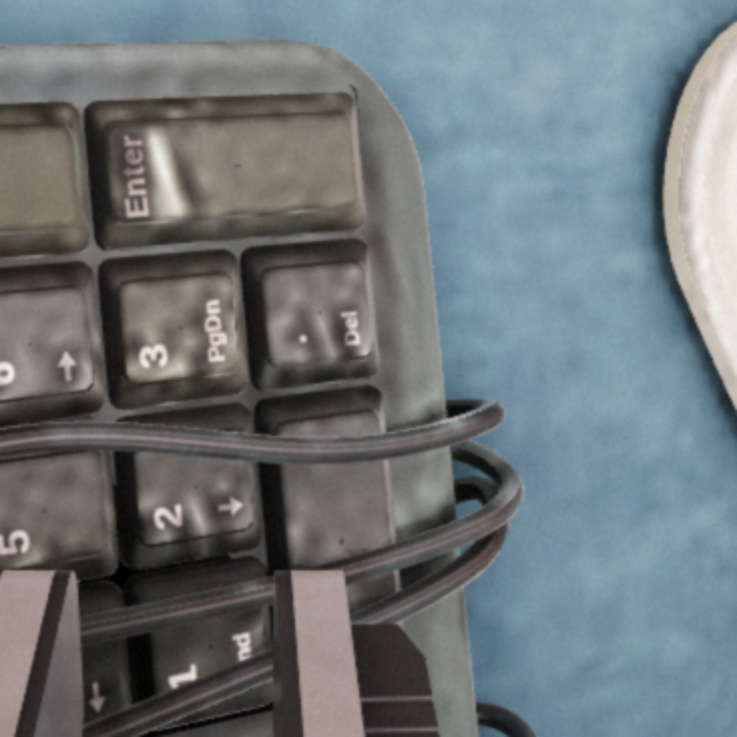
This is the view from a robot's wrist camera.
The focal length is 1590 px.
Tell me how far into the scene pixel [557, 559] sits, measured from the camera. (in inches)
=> 9.6 inches
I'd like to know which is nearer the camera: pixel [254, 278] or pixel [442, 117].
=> Pixel [254, 278]
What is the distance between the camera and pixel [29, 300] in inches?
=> 7.1 inches
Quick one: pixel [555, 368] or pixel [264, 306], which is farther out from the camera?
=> Pixel [555, 368]
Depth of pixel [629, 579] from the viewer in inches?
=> 9.9 inches
